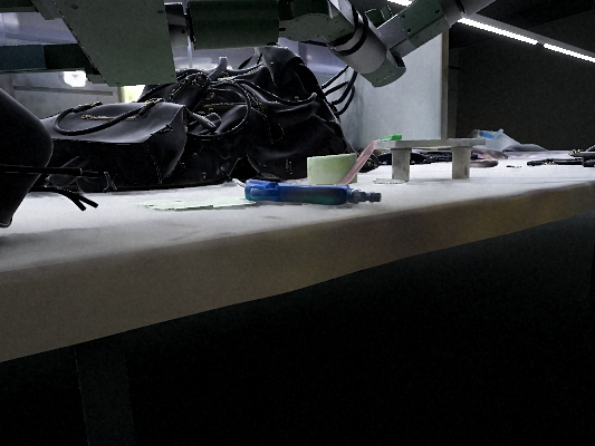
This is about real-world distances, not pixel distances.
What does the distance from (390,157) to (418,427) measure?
1.39 metres

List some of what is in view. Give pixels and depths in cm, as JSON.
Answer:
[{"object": "black handbag", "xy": [161, 126], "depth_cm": 73.9}, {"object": "blue air blow gun", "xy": [276, 192], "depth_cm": 46.1}, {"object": "pink ribbon strip", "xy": [357, 165], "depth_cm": 75.0}]

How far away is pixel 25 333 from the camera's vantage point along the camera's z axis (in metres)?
0.21

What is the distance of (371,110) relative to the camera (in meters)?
1.02

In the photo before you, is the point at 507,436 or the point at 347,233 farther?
the point at 507,436

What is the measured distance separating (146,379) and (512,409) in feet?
4.12

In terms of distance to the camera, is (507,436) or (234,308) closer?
(507,436)

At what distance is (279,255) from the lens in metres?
0.29

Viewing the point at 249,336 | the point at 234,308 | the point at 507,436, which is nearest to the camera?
the point at 507,436

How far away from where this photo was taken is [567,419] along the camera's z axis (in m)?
1.10

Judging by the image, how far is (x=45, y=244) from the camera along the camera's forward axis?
27.0 cm

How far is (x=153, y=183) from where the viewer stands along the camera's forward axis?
0.73 meters

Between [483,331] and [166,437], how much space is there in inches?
53.69

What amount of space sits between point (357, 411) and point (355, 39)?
3.590 ft

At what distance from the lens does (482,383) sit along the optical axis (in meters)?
1.29

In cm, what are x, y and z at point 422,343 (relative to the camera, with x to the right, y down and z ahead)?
(53.3, 51.6, 156.8)

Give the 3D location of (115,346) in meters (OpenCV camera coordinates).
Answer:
(-0.217, 0.147, 0.434)

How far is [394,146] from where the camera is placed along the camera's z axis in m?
0.73
